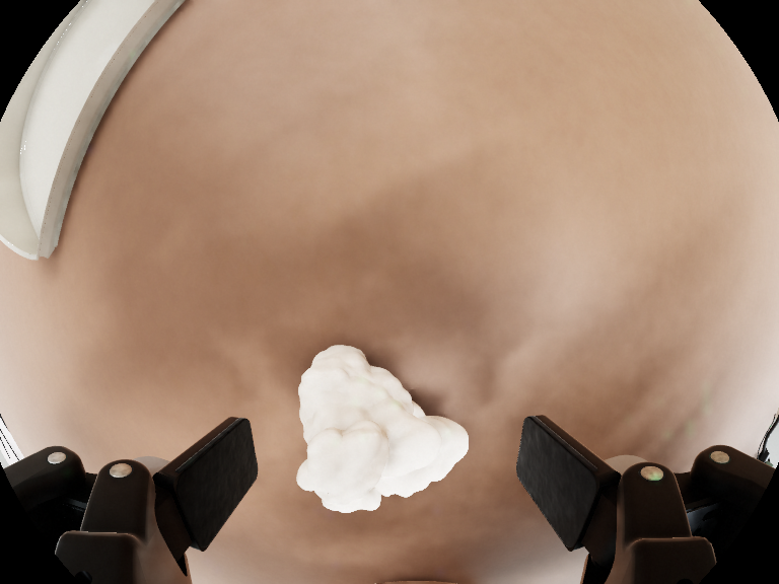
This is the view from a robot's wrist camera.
(1) Side offset from my fingertips to point (521, 332)? Tell me briefly.
Solution: Approximately 0.045m right.
(2) Q: Based on the wrist camera image, which vertical direction must the end effector shift to point directly at point (61, 326)? Tell me briefly.
Solution: Up from the camera's view.
(3) In the tool frame, what is the left/right and up/down move toward point (466, 485)? Tell me briefly.
Solution: Correction is 0.034m right and 0.037m down.
(4) Please report the up or down distance, in the wrist camera image, between the gripper's pointing line and point (521, 332). Tell me briefly.
Solution: 0.033m up.
(5) how far is point (61, 326) off the gripper centerline, left or right? Tell me briefly.
Solution: Should be 0.195m left.
